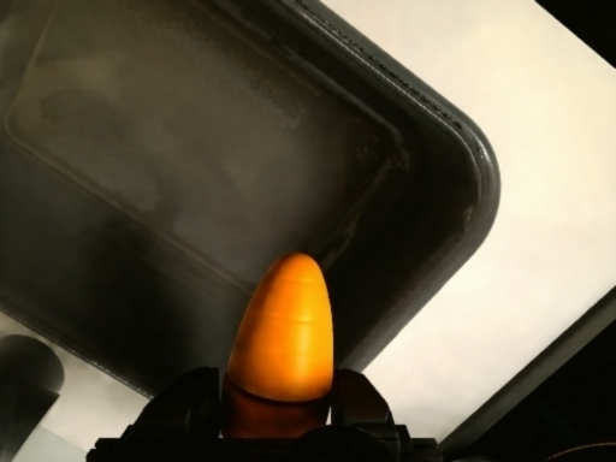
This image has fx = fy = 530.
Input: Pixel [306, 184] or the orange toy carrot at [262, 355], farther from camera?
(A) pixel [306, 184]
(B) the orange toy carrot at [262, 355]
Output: A
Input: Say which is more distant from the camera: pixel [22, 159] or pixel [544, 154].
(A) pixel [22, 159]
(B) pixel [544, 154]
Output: A
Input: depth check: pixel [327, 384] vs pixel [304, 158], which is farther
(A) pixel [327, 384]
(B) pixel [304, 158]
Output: B
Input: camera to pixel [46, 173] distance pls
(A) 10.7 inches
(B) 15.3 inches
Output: A
